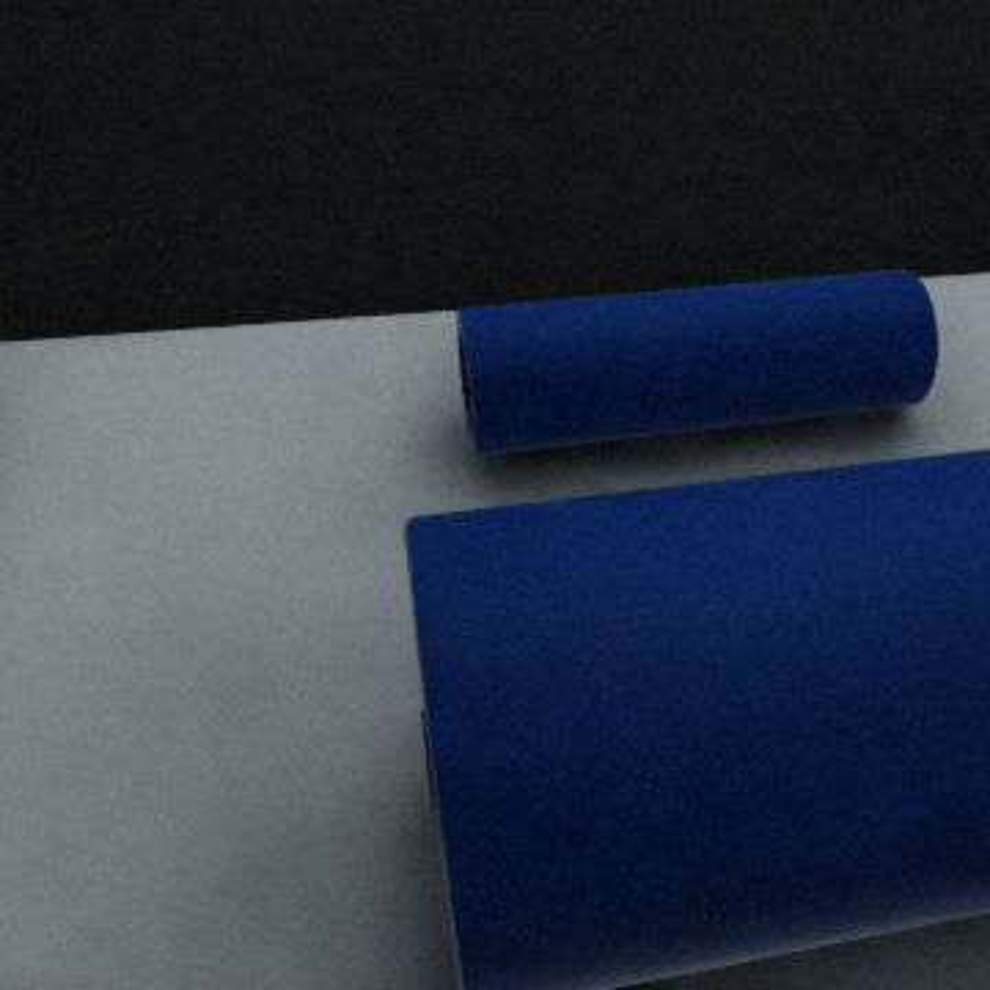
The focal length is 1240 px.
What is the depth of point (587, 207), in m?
0.181
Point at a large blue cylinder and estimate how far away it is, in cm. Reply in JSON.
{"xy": [768, 768], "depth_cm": 7.3}
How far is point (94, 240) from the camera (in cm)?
16.7
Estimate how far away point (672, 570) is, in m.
0.077
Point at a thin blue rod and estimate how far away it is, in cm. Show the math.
Position in the image: (815, 358)
Opposite edges: (462, 382), (937, 330)
Size in the image = sqrt((937 - 462)**2 + (382 - 330)**2) = 478 px
Real size ~ 5.0 cm
Depth = focal length * real size / size in the image = 1240 * 5.0 / 478 = 13.0 cm
